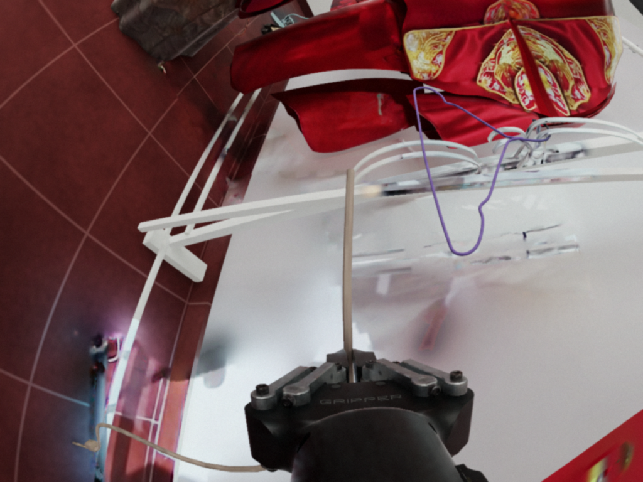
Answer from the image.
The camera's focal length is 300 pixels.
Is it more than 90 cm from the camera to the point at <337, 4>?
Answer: yes
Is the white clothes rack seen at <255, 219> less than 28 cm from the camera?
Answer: no
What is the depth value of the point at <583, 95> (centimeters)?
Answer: 59.7 cm
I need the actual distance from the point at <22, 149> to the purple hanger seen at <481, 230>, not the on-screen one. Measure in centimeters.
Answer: 93.6 cm
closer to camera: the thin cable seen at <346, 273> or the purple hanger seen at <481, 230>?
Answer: the thin cable
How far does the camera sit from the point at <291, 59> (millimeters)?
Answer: 855 mm
